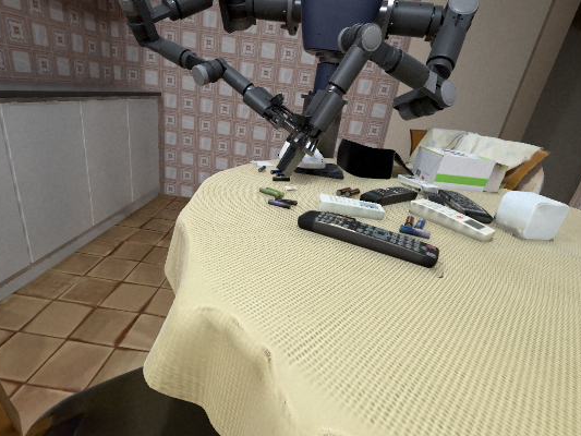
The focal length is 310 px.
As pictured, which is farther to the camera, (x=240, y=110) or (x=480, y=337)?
(x=240, y=110)

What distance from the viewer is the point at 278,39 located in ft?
7.47

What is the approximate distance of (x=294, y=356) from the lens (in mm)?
257

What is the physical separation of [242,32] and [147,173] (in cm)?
130.7

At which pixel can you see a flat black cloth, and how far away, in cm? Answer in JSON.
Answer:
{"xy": [333, 169], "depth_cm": 87.3}

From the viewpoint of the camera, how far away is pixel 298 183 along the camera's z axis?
74.2cm

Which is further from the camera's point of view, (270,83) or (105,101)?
(270,83)

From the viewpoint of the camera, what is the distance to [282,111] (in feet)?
2.96

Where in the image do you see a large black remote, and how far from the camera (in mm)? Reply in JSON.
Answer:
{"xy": [371, 241], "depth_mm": 452}

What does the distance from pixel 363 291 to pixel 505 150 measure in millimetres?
1052

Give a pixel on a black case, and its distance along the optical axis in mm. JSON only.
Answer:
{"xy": [378, 166], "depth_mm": 881}

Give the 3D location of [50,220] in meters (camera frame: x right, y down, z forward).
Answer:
(-1.211, 0.014, 1.503)

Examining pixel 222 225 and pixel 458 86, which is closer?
pixel 222 225

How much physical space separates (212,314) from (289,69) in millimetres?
2392

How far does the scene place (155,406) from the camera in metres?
0.55

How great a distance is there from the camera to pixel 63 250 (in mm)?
1650

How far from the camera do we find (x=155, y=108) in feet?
7.83

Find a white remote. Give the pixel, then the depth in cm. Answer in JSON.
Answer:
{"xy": [437, 212], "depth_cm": 60.5}

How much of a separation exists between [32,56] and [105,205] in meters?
0.91

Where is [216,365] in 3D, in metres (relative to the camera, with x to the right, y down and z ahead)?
(-0.074, 0.146, 0.301)

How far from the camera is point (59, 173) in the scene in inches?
59.55

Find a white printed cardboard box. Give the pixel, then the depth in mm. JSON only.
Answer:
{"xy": [433, 170], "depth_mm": 908}
